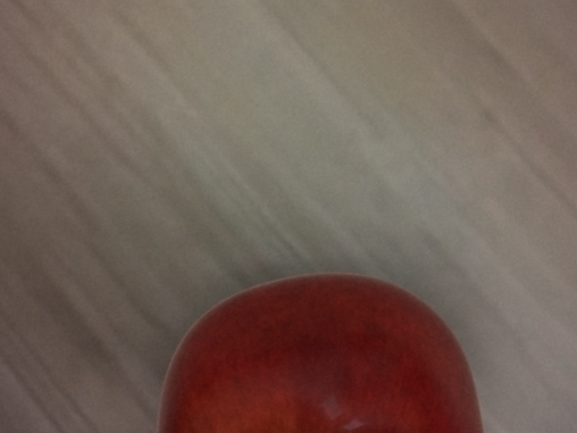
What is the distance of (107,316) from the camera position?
129 millimetres

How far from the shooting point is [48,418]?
5.06 inches

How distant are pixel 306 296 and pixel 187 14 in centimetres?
11.3

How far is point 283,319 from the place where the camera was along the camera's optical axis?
7.0cm

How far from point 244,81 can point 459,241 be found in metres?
0.093

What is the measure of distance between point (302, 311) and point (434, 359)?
0.025 meters

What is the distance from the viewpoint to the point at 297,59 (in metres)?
0.130

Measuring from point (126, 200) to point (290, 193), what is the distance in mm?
58

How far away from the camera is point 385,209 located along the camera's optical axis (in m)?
0.127

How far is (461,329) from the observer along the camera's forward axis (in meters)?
0.124

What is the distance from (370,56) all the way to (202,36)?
0.060 m

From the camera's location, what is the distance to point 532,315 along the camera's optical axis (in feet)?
0.405

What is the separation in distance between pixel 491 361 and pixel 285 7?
141mm

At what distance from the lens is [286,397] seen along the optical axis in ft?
0.192

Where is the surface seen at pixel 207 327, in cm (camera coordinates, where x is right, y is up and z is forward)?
(-1.7, -2.3, 7.7)

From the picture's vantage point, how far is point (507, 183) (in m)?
0.126

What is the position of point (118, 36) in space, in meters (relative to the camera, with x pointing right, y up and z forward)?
(-0.062, 0.065, 0.133)

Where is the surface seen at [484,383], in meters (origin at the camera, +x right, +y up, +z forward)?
(0.066, -0.056, 0.123)
